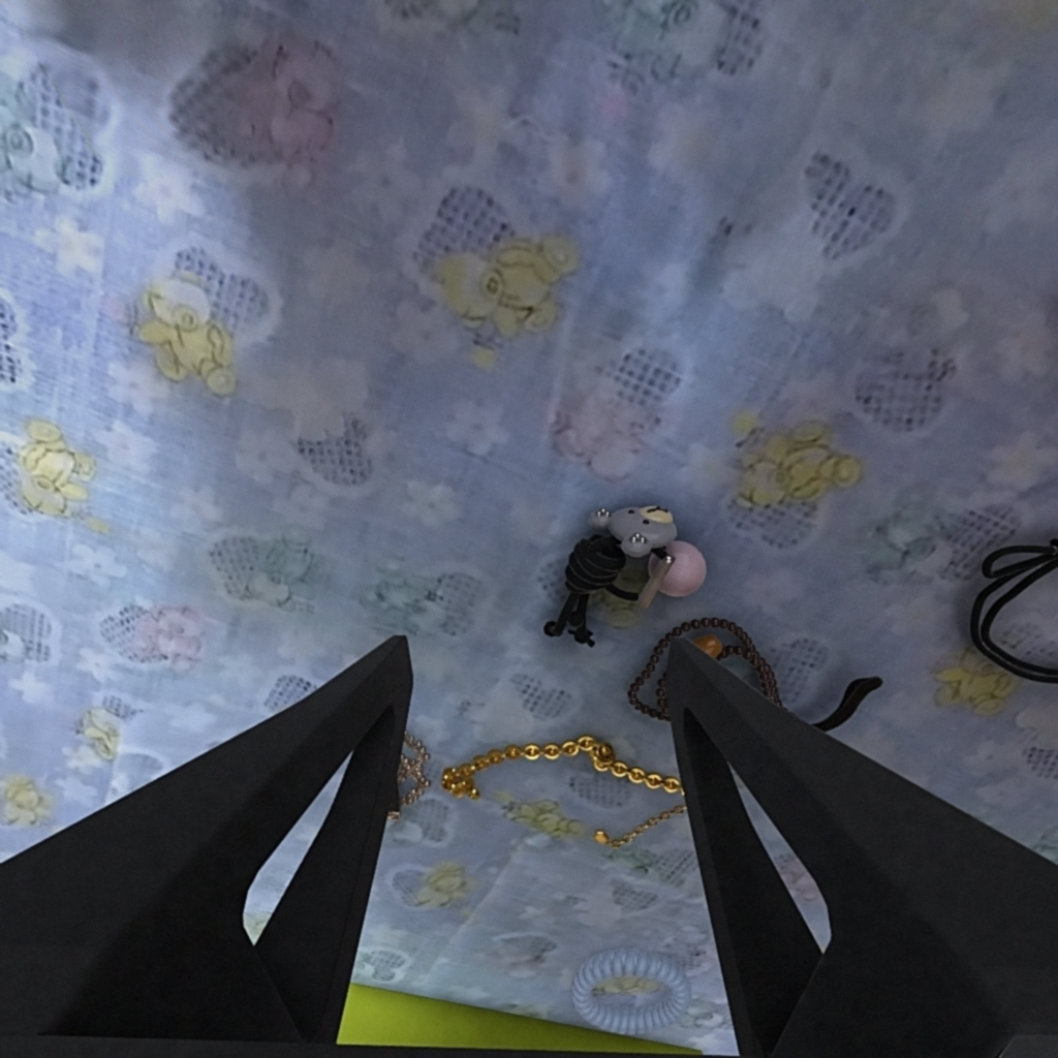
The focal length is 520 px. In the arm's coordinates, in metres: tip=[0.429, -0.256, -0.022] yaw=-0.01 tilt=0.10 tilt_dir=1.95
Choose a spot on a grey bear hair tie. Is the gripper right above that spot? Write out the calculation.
Grey bear hair tie: at (590, 556)
Where the gripper would land: (545, 564)
Offset right in the picture ≈ 0.013 m
Offset up in the picture ≈ 0.011 m
Picture right, in the arm's axes = (cos(yaw), sin(yaw)) = (cos(-0.01), sin(-0.01)) = (1.000, -0.010)
Picture up, in the arm's axes = (-sin(yaw), cos(yaw)) = (0.010, 1.000)
Move = offset right · picture right + offset up · picture up = 0.013 · (1.000, -0.010) + 0.011 · (0.010, 1.000) = (0.013, 0.011) m
New position = tip + move = (0.429, -0.256) + (0.013, 0.011) = (0.442, -0.245) m
Length of the move = √(0.013² + 0.011²) = 0.017 m
Lined up (within 0.02 m)? 0.017 < 0.02, so yes
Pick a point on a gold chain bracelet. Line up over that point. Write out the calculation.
Gold chain bracelet: at (481, 763)
Where the gripper would land: (545, 564)
Offset right in the picture ≈ -0.022 m
Offset up in the picture ≈ -0.078 m
Picture right, in the arm's axes = (cos(yaw), sin(yaw)) = (cos(-0.01), sin(-0.01)) = (1.000, -0.010)
Picture up, in the arm's axes = (-sin(yaw), cos(yaw)) = (0.010, 1.000)
Move = offset right · picture right + offset up · picture up = -0.022 · (1.000, -0.010) + (-0.078) · (0.010, 1.000) = (-0.023, -0.078) m
New position = tip + move = (0.429, -0.256) + (-0.023, -0.078) = (0.406, -0.334) m
Length of the move = √((-0.023)² + (-0.078)²) = 0.081 m
Lined up to begin with (within 0.02 m)? 0.081 ≥ 0.02, so no
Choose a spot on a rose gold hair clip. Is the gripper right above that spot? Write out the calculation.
Rose gold hair clip: at (415, 773)
Where the gripper would land: (545, 564)
Offset right in the picture ≈ -0.048 m
Offset up in the picture ≈ -0.086 m
Picture right, in the arm's axes = (cos(yaw), sin(yaw)) = (cos(-0.01), sin(-0.01)) = (1.000, -0.010)
Picture up, in the arm's axes = (-sin(yaw), cos(yaw)) = (0.010, 1.000)
Move = offset right · picture right + offset up · picture up = -0.048 · (1.000, -0.010) + (-0.086) · (0.010, 1.000) = (-0.049, -0.086) m
New position = tip + move = (0.429, -0.256) + (-0.049, -0.086) = (0.380, -0.342) m
Length of the move = √((-0.049)² + (-0.086)²) = 0.099 m
Lined up (within 0.02 m)? 0.099 ≥ 0.02, so no
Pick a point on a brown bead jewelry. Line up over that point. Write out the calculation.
Brown bead jewelry: at (756, 661)
Where the gripper would land: (545, 564)
Offset right in the picture ≈ 0.066 m
Offset up in the picture ≈ -0.029 m
Picture right, in the arm's axes = (cos(yaw), sin(yaw)) = (cos(-0.01), sin(-0.01)) = (1.000, -0.010)
Picture up, in the arm's axes = (-sin(yaw), cos(yaw)) = (0.010, 1.000)
Move = offset right · picture right + offset up · picture up = 0.066 · (1.000, -0.010) + (-0.029) · (0.010, 1.000) = (0.066, -0.030) m
New position = tip + move = (0.429, -0.256) + (0.066, -0.030) = (0.495, -0.286) m
Length of the move = √(0.066² + (-0.030)²) = 0.072 m
Lined up to begin with (within 0.02 m)? 0.072 ≥ 0.02, so no
